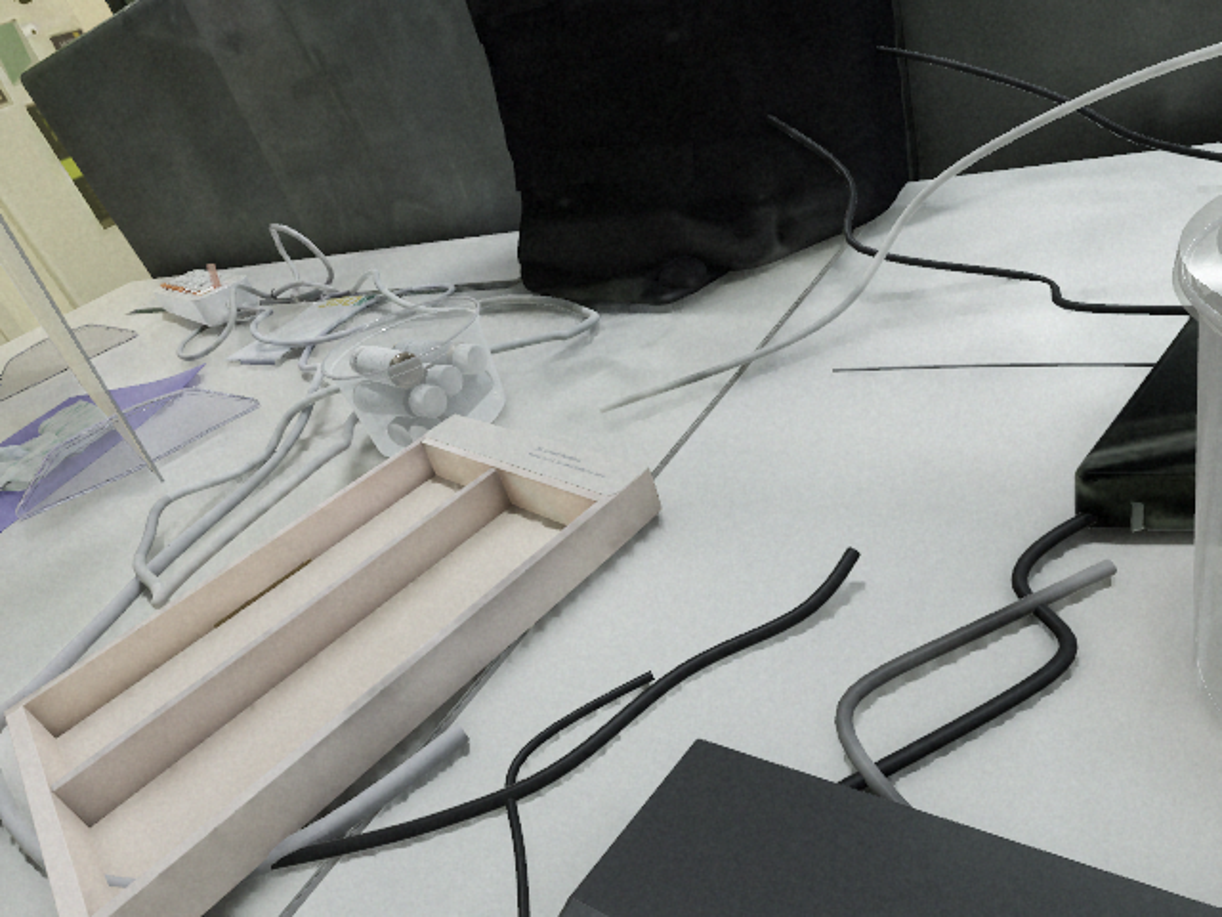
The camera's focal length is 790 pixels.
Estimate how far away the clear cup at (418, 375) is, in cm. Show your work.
Real span ≈ 10.0 cm
Edge pixels: (347, 400), (490, 350)
Apparent span = √((490 − 347)² + (400 − 350)²) = 151 px
Depth = focal length × real span / apparent span = 790 × 10.0 / 151 = 52.3 cm
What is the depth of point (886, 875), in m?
0.184
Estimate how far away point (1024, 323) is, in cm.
44.7
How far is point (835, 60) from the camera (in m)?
0.574
